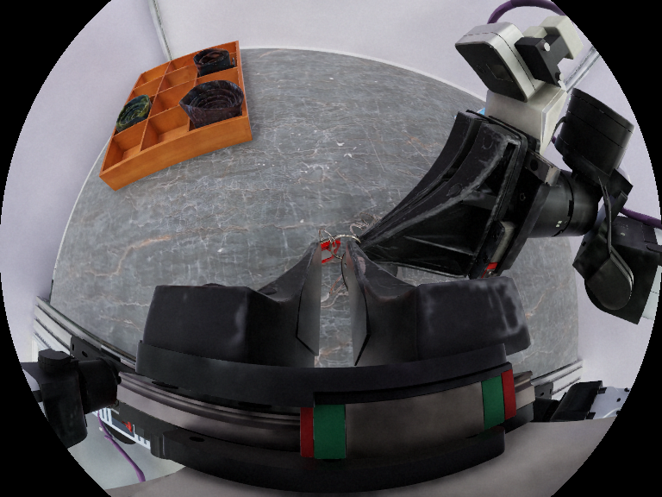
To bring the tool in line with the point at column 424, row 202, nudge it right.
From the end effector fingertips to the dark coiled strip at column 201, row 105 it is 30 cm.
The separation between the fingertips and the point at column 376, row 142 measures 26 cm.
